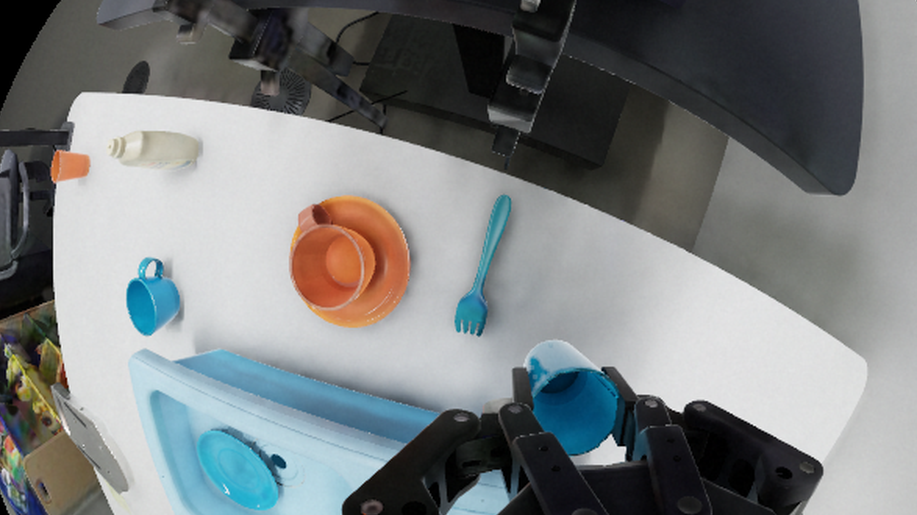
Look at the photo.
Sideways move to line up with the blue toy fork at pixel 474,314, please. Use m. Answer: Approximately 0.048 meters left.
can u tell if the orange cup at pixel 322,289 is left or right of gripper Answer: Looks like left.
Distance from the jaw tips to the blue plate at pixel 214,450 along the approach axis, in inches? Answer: 2.6 inches.
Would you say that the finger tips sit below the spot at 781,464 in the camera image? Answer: No.
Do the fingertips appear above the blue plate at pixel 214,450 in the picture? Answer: Yes.
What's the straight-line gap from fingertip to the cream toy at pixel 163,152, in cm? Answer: That's about 34.8 centimeters.
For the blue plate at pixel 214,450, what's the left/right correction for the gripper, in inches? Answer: Something like 12.2 inches left.
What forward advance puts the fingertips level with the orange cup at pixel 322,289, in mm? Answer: 87 millimeters more.
